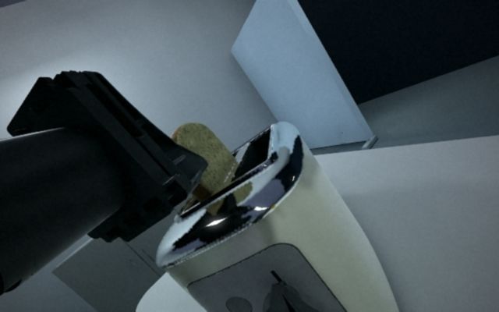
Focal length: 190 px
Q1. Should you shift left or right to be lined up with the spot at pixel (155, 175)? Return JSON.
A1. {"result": "left"}

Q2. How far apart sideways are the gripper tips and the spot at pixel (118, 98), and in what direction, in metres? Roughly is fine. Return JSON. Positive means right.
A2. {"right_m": -0.10}

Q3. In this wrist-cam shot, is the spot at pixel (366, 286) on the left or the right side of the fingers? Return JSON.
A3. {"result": "right"}

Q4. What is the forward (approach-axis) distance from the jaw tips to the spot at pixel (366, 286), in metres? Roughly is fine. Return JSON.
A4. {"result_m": 0.02}

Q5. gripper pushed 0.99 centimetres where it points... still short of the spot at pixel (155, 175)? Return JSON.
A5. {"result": true}

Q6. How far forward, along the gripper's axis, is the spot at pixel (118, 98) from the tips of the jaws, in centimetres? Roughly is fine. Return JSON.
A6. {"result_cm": 6}

